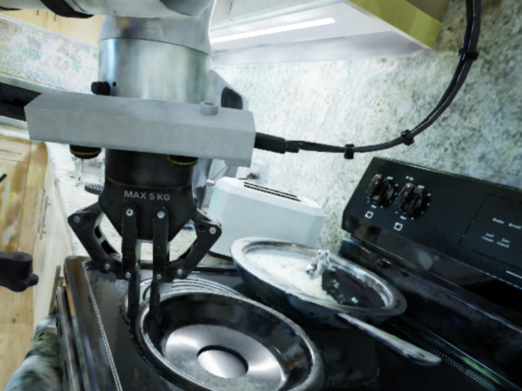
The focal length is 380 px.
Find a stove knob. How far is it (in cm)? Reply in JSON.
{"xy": [411, 198], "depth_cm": 69.5}
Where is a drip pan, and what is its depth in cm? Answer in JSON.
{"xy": [261, 369], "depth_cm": 36.8}
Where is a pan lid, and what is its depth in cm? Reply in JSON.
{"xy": [356, 295], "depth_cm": 61.4}
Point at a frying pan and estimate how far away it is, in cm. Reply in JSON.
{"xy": [412, 351], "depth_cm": 35.0}
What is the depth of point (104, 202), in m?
0.321
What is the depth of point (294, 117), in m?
1.193
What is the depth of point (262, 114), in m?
1.354
